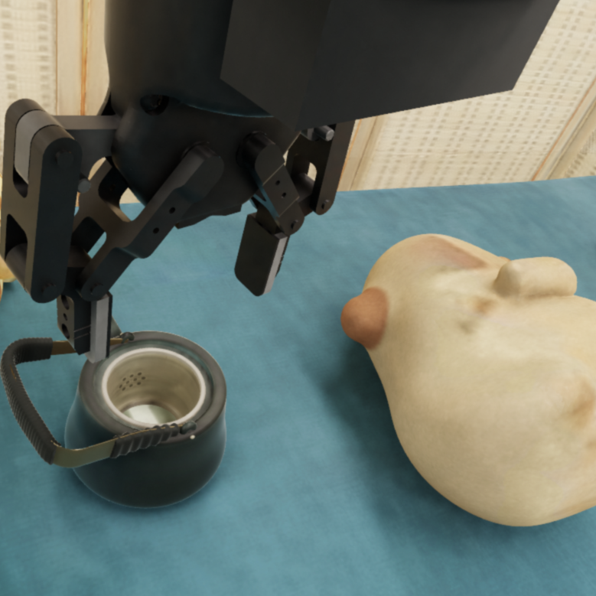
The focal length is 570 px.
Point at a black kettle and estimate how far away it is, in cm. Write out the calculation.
Location: (92, 428)
Opposite edges: (28, 439), (226, 388)
Size in the image = sqrt((226 - 28)^2 + (439 - 388)^2) = 204 px
Real size: about 10.8 cm
Depth = focal length * real size / size in the image = 570 * 10.8 / 204 = 30.2 cm
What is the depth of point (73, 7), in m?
0.684
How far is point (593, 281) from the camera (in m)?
0.612
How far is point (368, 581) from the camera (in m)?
0.322
